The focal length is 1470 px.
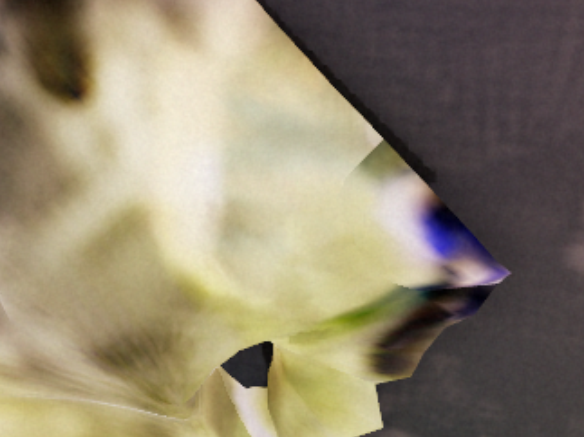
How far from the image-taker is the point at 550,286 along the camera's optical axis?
161mm

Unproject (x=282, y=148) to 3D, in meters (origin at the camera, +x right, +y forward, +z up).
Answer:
(-0.001, 0.146, 0.007)

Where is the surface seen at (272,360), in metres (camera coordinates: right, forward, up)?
(-0.002, 0.170, -0.016)

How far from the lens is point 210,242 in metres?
0.155

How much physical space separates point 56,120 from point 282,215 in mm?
25

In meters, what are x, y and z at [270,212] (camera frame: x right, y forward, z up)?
(-0.002, 0.152, 0.001)

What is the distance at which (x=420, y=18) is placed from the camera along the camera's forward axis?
0.142 meters

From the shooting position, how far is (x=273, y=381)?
0.558 ft

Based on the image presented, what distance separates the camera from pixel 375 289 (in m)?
0.154

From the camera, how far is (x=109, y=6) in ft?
0.457

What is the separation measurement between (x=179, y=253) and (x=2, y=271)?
0.018 m

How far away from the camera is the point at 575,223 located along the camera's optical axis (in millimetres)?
156

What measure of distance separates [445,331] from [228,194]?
0.031 m

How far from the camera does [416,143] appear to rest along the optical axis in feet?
0.494

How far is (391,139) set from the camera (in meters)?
0.151

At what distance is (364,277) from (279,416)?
0.026m
